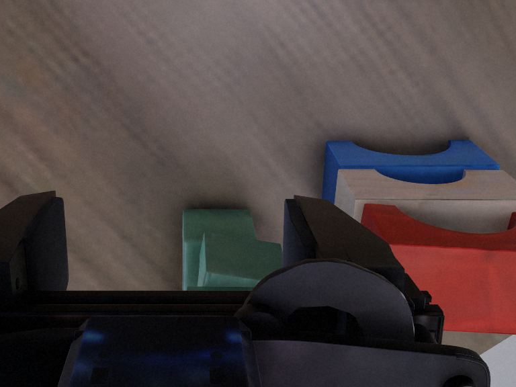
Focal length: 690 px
Identify whether the end effector should move up or down in the wrist image to point at the point at [480, 18].
Up
Where does the point at [145, 243] sit laterally compared with the fingertips?
Left 1.5 centimeters
Should the end effector go left or right so it's aligned with the point at [480, 18]?
Right
Up or down in my own frame, to aim at the point at [145, 243]?
Down
